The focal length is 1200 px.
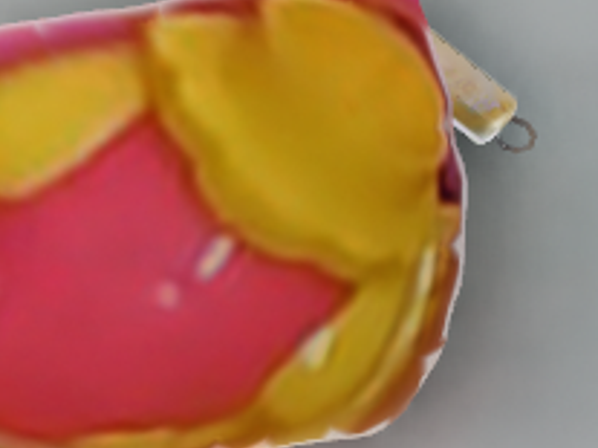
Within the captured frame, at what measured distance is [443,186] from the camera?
14.5 cm

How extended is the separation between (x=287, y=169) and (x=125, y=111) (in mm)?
19

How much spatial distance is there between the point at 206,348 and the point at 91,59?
36 millimetres

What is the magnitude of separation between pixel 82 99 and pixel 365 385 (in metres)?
0.05

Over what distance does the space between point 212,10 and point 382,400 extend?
51mm

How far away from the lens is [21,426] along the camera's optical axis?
0.14 m

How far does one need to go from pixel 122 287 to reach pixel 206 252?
10 mm

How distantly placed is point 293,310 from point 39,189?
0.106 ft

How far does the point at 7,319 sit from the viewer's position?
13.7 centimetres

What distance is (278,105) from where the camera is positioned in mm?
137

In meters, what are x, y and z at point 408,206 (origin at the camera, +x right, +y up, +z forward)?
(0.013, 0.002, 0.142)

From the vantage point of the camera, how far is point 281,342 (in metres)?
0.14

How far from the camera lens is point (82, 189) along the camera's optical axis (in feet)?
0.44

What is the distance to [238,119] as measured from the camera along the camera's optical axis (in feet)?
0.45

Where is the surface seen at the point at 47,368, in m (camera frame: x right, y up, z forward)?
(-0.029, -0.017, 0.138)

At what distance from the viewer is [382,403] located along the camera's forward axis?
0.15 m

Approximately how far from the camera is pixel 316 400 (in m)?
0.14

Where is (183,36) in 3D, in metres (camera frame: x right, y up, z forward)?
(-0.013, 0.022, 0.139)
